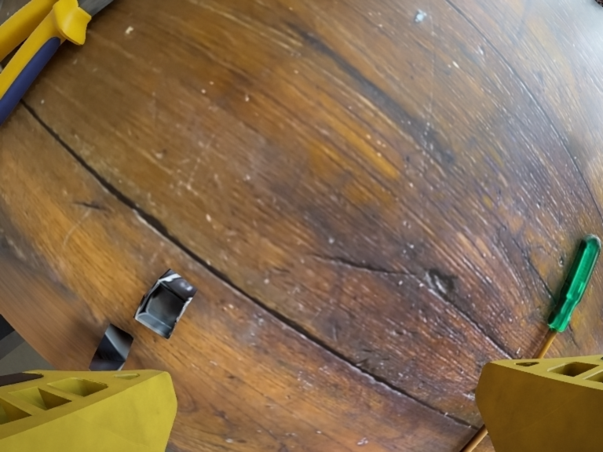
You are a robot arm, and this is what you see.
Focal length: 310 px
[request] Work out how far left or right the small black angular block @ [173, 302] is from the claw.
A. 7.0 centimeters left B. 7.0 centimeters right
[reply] A
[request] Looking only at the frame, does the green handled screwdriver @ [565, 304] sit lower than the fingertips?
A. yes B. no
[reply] B
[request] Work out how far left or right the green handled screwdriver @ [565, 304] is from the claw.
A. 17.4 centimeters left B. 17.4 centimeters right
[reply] B
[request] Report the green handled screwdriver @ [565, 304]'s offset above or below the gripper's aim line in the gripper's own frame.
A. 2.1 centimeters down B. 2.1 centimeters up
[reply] A
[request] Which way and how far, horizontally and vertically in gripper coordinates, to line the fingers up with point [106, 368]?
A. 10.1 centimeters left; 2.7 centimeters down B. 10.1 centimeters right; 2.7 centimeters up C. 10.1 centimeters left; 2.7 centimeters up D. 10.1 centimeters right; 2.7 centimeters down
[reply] A
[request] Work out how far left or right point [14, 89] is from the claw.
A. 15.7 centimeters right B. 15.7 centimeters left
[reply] B
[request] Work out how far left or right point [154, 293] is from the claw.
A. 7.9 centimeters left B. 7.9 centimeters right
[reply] A
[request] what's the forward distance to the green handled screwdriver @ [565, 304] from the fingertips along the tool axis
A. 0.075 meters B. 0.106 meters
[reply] A
